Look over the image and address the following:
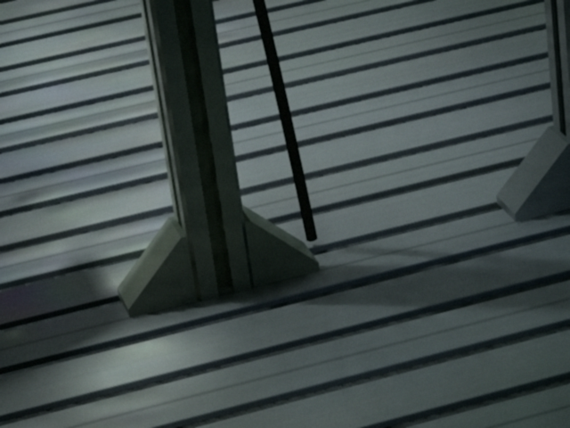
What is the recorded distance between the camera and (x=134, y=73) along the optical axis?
1.353m

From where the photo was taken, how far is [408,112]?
4.073 feet

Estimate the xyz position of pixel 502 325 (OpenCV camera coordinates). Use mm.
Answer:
(103, 53, 999)

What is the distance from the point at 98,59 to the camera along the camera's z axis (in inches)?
54.49

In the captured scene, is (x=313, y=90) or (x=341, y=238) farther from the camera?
(x=313, y=90)

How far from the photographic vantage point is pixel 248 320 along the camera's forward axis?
3.396ft

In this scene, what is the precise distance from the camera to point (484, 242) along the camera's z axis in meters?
1.079

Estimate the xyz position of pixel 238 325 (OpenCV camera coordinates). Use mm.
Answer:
(-23, 55, 1032)

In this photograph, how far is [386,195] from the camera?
115.1 centimetres

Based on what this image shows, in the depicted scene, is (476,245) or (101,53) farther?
(101,53)

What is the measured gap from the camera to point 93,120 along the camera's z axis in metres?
1.290

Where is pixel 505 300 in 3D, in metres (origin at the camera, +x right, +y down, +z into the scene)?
(0.107, 0.042, 1.021)

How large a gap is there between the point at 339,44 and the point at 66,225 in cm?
27.7

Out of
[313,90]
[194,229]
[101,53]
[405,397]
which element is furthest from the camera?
[101,53]

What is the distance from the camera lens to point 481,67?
1292 millimetres

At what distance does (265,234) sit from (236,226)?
1.7cm

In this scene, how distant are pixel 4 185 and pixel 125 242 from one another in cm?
12.0

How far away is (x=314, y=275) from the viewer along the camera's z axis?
1069 millimetres

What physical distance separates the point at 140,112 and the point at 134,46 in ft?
0.379

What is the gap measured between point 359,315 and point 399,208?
11.7 cm

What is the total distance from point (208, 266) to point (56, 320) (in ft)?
0.269

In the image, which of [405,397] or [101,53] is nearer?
[405,397]

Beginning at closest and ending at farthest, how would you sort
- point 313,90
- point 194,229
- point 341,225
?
point 194,229
point 341,225
point 313,90
